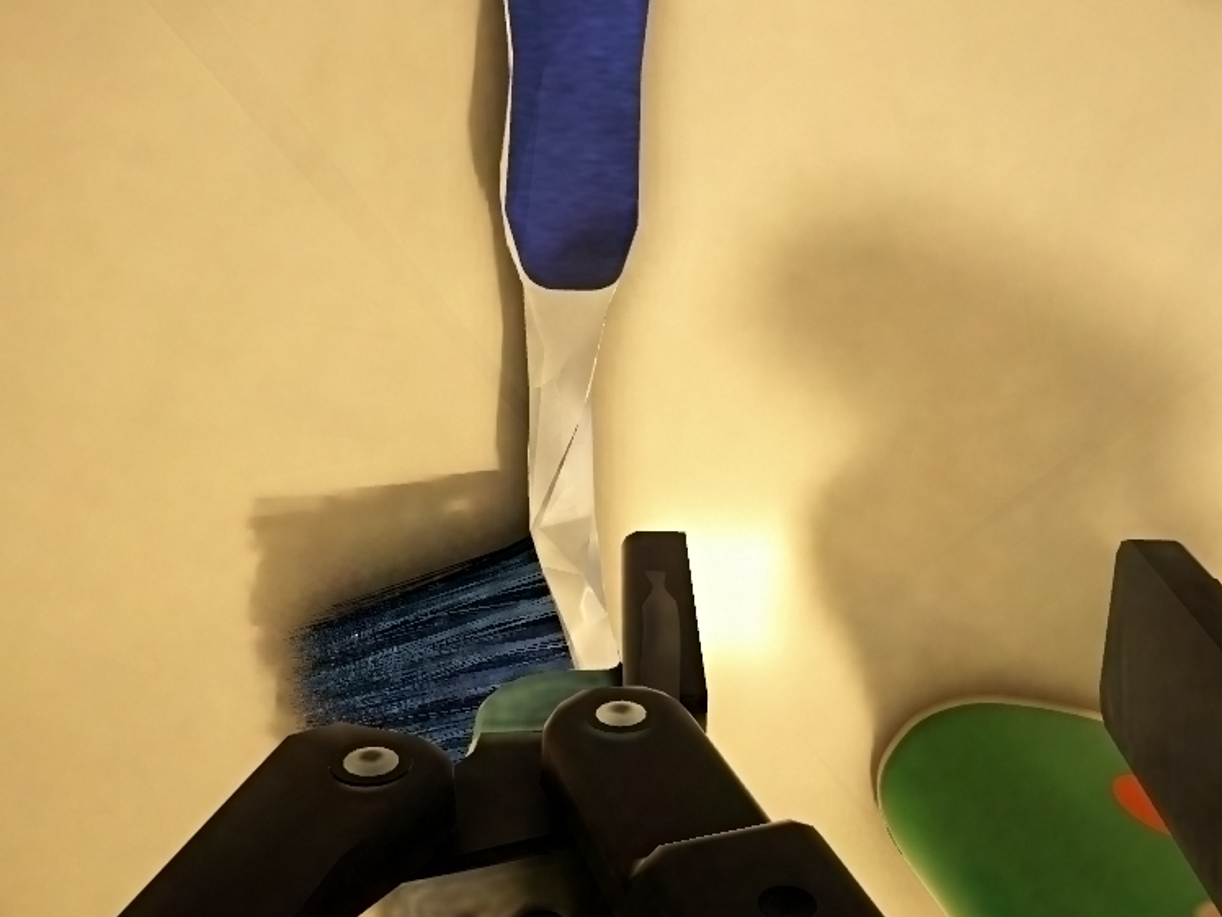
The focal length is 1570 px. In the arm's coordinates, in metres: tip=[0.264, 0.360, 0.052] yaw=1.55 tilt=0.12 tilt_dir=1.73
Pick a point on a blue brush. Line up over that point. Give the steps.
Blue brush: pixel (557, 123)
Where the gripper would land: (680, 301)
Gap right in the picture ≈ -0.026 m
Gap up in the picture ≈ 0.037 m
Picture right, in the arm's axes = (cos(yaw), sin(yaw)) = (cos(1.55), sin(1.55)) = (0.021, 1.000)
Picture up, in the arm's axes = (-sin(yaw), cos(yaw)) = (-1.000, 0.021)
Move = gap right × picture right + gap up × picture up = -0.026 × (0.021, 1.000) + 0.037 × (-1.000, 0.021) = (-0.038, -0.025) m
New position = tip + move = (0.264, 0.360) + (-0.038, -0.025) = (0.226, 0.335) m
Distance to move = √((-0.038)² + (-0.025)²) = 0.045 m
Lined up to begin with (within 0.02 m)? 0.045 ≥ 0.02, so no
